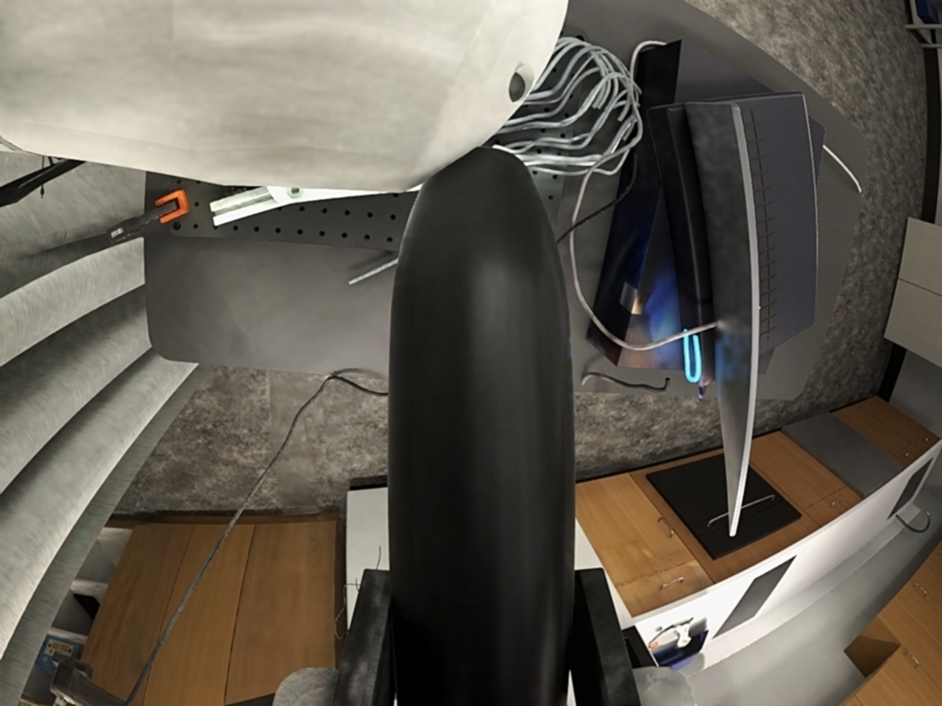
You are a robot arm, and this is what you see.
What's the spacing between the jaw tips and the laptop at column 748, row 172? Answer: about 0.22m
